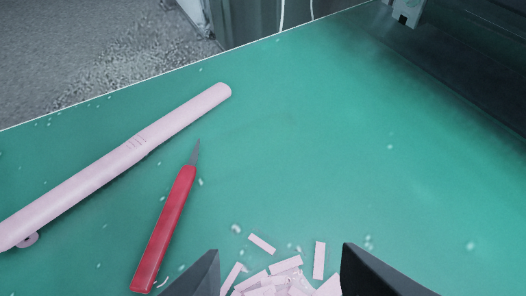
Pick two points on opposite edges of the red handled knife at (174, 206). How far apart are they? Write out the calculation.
Actual span ≈ 13.8 cm
Opposite edges: (138, 292), (198, 151)
Span in pixels = √((198 − 138)² + (292 − 151)²) = 153 px
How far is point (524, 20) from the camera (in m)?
0.294
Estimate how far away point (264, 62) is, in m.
0.419
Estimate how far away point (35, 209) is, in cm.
26.3
